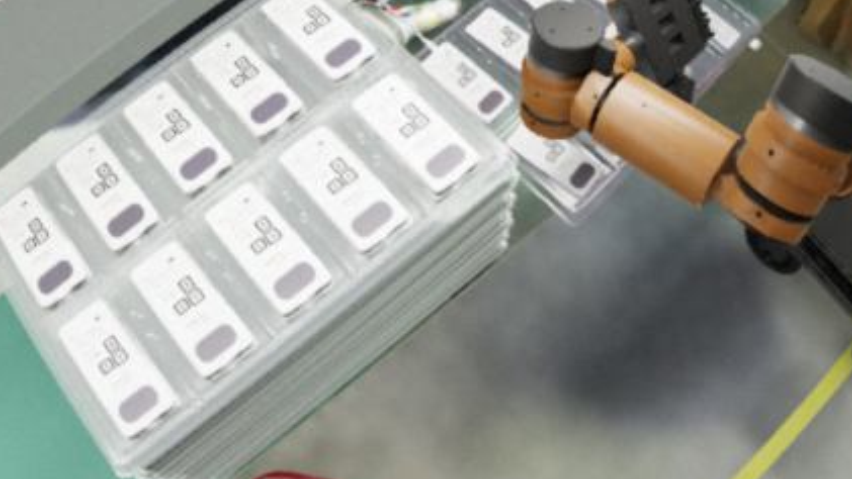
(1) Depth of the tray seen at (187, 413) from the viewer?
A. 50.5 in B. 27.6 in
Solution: B.
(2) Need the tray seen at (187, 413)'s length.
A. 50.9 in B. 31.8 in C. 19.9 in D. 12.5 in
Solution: C.
